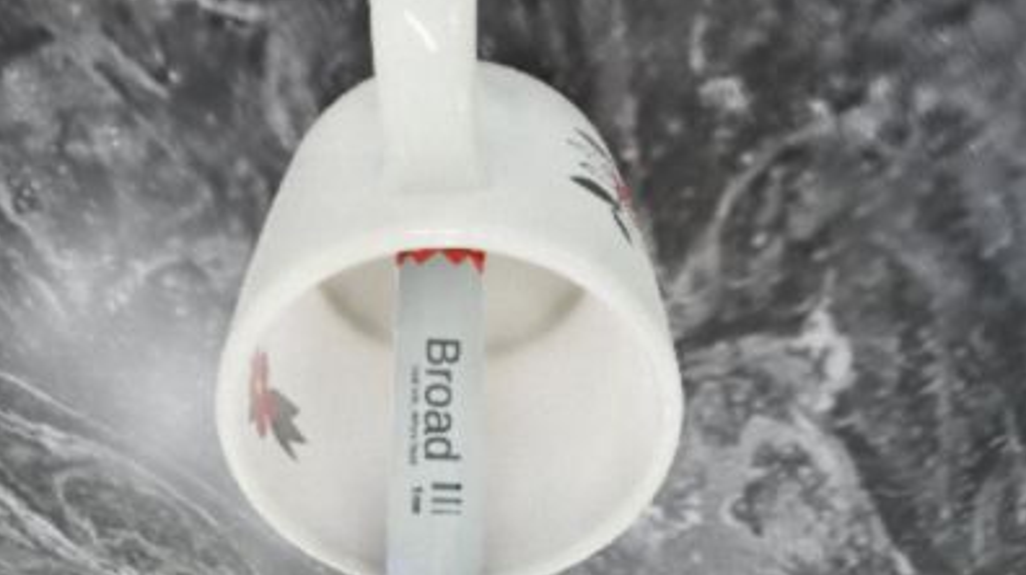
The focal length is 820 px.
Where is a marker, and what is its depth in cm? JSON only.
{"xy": [433, 322], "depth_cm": 18.0}
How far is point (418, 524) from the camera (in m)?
0.159
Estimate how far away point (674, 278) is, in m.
0.251
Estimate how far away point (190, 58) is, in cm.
22.5
